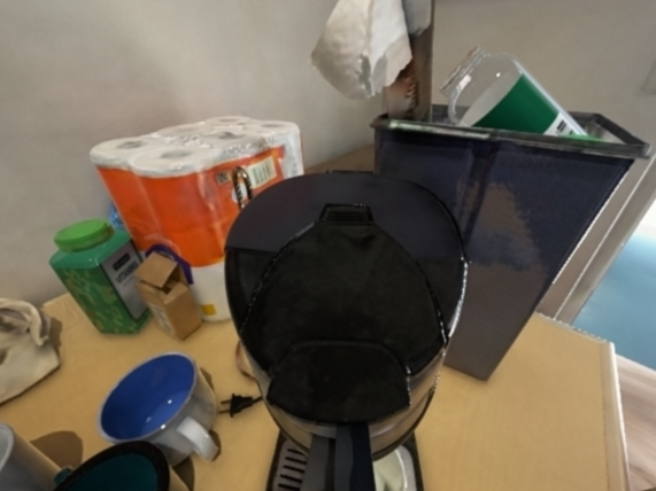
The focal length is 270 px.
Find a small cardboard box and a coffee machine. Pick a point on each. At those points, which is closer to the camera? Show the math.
Small cardboard box: at (155, 282), depth ≈ 41.1 cm
Coffee machine: at (346, 306), depth ≈ 12.5 cm
Compare the depths: 12.5 < 41.1
Closer: coffee machine
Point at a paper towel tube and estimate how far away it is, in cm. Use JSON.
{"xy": [380, 14], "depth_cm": 17.8}
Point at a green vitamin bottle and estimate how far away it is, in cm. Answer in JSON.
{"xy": [103, 298], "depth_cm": 42.7}
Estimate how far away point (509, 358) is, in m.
0.439
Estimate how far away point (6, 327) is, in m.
0.410
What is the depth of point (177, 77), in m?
0.601
